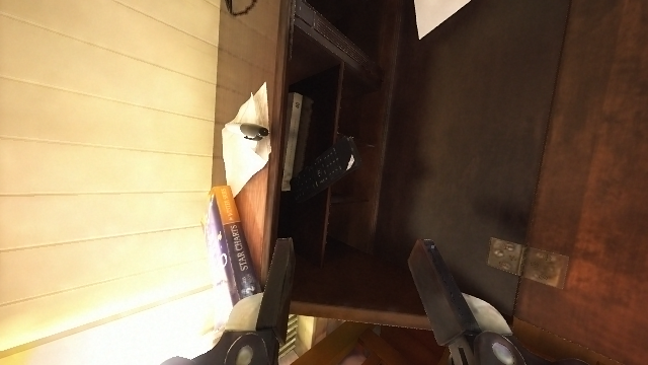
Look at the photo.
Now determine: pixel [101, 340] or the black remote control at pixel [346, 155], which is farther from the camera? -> Pixel [101, 340] sits farther back.
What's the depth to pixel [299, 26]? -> Approximately 0.252m.
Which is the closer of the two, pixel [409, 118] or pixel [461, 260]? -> Should be pixel [461, 260].
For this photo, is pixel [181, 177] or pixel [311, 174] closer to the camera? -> I'd say pixel [311, 174].
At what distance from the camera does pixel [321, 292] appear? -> Close to 0.275m.
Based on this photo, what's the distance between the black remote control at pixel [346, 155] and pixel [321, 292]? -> Straight line: 0.201m.
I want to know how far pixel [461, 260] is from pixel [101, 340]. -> Estimated: 0.651m.
